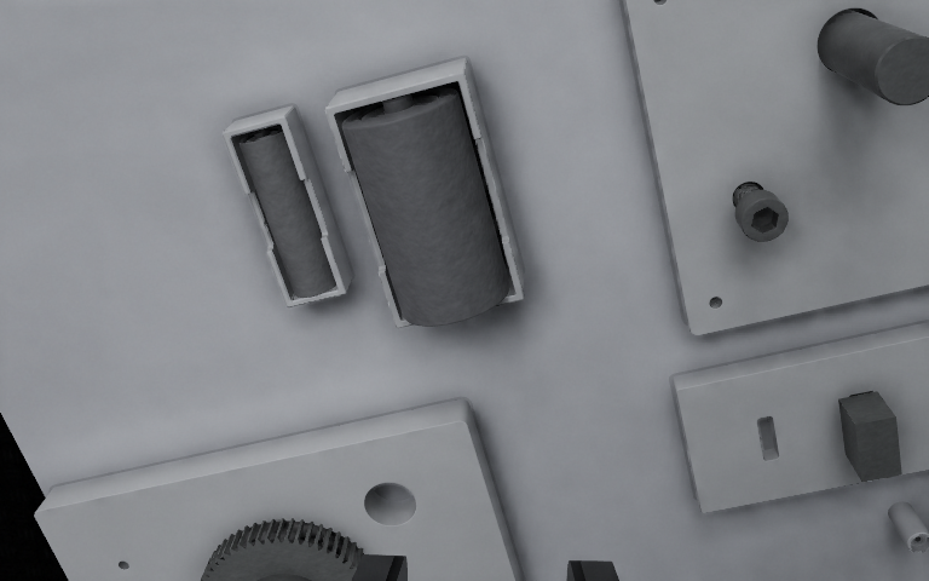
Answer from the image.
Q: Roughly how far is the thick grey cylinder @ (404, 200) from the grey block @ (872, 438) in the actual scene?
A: 15cm.
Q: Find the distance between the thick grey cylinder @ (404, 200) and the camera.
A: 24cm.
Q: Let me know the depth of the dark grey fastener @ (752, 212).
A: 25cm.
